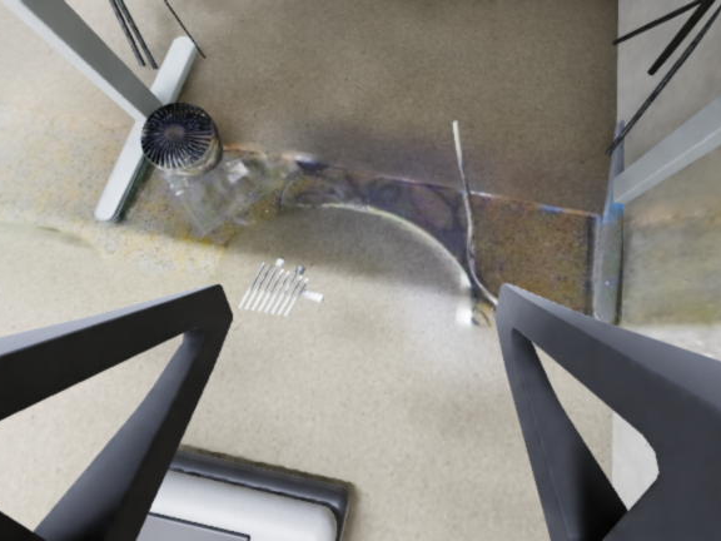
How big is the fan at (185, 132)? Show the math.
True size ~ 21.1 cm
Edges: (172, 173), (195, 105)
Size in the image = sqrt((195 - 172)**2 + (173 - 105)**2) = 72 px
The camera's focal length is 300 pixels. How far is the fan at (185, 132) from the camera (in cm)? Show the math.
Depth = focal length * true size / size in the image = 300 * 21.1 / 72 = 87.9 cm
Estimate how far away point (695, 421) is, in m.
0.034
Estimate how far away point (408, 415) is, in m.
0.738
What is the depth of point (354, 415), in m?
0.735
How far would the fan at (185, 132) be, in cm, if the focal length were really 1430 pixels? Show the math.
Depth = focal length * true size / size in the image = 1430 * 21.1 / 72 = 419.1 cm
